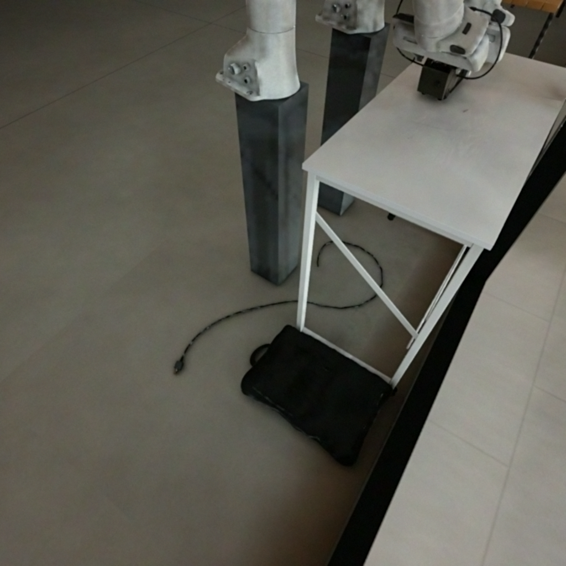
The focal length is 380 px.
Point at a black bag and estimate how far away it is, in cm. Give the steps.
Position in the image: (295, 378)
Edges: (292, 426), (338, 351)
Apparent size = sqrt((338 - 292)**2 + (426 - 351)**2) = 88 px
True size ~ 28.4 cm
Distance from the camera = focal length * true size / apparent size = 380 * 28.4 / 88 = 122.6 cm
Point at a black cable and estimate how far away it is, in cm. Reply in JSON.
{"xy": [179, 366], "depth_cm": 131.8}
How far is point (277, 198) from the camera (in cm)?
118.2
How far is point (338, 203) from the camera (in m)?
1.747
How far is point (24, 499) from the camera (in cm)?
109.0
